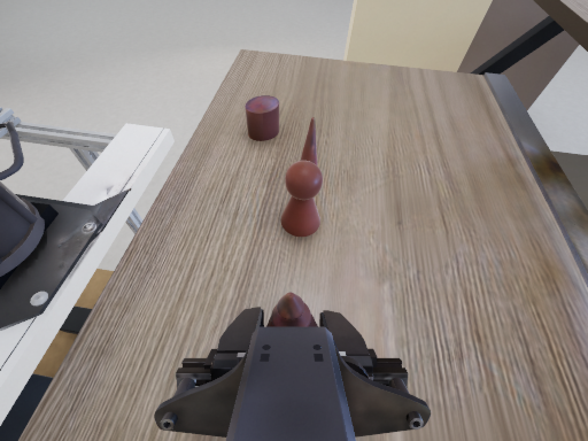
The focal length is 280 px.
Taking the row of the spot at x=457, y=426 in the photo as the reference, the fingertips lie above it.
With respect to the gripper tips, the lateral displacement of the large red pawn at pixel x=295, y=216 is 0.003 metres to the right.
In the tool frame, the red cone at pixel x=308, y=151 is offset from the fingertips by 0.015 metres to the right, 0.109 metres up and 0.125 metres forward.
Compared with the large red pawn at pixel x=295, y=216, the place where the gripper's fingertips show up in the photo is lower.
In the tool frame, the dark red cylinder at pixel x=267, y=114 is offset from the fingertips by 0.029 metres to the left, 0.152 metres up and 0.181 metres forward.
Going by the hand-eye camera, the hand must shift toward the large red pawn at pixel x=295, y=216 up.
